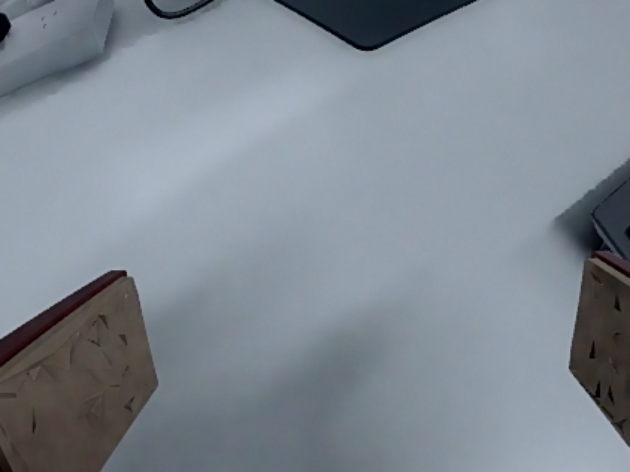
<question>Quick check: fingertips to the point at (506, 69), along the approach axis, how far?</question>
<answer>~193 mm</answer>
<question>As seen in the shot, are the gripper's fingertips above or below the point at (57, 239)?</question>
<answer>below</answer>
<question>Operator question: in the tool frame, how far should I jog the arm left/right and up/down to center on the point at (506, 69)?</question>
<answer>right by 90 mm; up by 71 mm</answer>
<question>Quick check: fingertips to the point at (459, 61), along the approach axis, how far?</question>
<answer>~195 mm</answer>
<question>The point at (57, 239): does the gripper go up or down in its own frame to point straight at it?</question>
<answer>down</answer>
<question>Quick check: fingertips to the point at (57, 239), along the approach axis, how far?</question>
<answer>~111 mm</answer>
